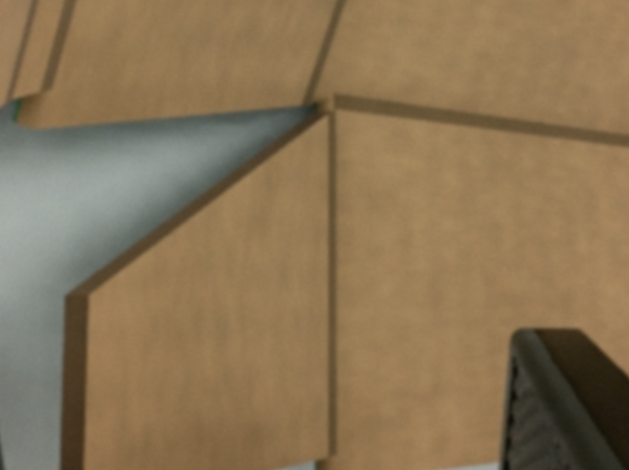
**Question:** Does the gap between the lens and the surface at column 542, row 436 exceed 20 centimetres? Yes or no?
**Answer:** no

